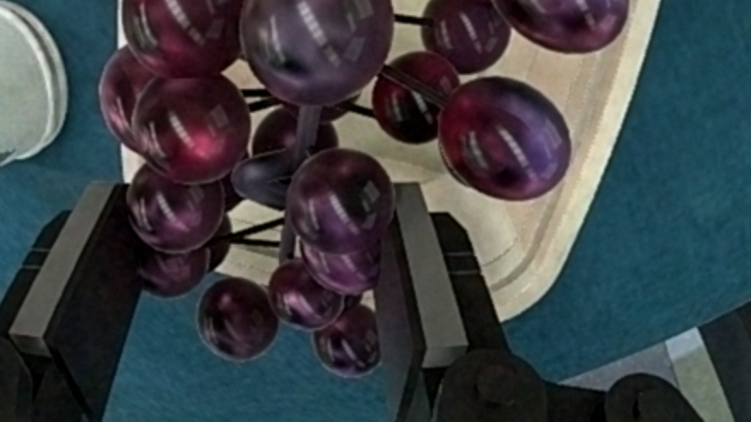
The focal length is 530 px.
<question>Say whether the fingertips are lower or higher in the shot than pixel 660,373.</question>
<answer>higher</answer>
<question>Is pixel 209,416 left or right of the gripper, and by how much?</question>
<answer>left 1.9 in</answer>
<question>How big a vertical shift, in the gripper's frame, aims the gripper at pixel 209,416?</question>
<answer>down 8.8 in</answer>
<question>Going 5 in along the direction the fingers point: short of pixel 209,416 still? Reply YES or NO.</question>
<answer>NO</answer>
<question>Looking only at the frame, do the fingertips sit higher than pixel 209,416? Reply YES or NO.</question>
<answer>YES</answer>
